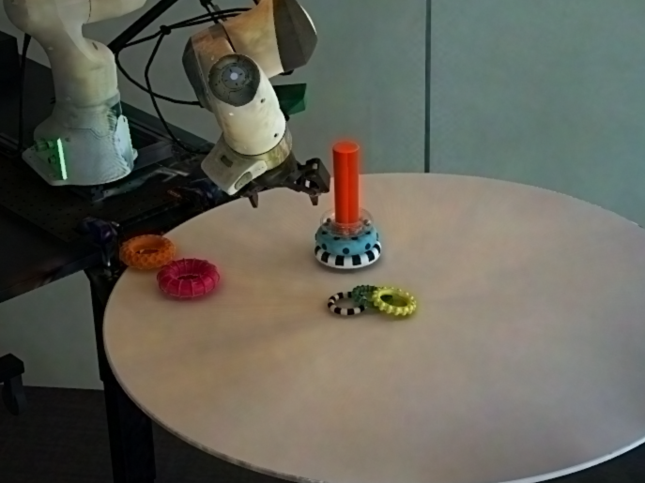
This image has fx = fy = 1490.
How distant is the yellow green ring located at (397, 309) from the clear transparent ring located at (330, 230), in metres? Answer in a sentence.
My estimate is 0.20 metres.
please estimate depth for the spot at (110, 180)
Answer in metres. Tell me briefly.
2.65 metres, roughly.
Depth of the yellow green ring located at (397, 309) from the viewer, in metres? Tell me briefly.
Roughly 2.20 metres.
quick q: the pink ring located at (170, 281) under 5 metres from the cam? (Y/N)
Y
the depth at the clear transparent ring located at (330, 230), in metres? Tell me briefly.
2.32 metres, roughly.
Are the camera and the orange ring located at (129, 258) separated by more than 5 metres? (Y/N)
N
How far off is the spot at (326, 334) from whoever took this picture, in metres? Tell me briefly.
Around 2.18 metres.
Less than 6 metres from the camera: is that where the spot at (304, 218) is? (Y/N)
Y
